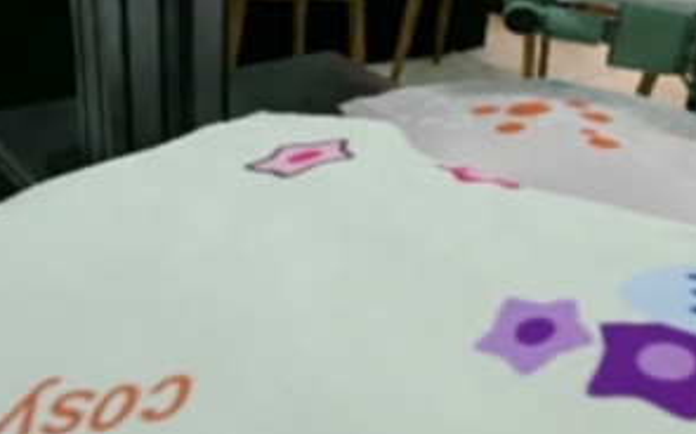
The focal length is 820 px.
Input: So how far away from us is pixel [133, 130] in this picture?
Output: Estimated at 90.3cm.
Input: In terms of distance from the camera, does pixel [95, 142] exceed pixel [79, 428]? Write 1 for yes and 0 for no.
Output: 1
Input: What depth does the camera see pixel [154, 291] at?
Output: Close to 47.2cm.
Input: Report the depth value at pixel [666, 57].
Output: Somewhere near 111.9cm.
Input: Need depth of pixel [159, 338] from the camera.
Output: Its depth is about 43.1cm.
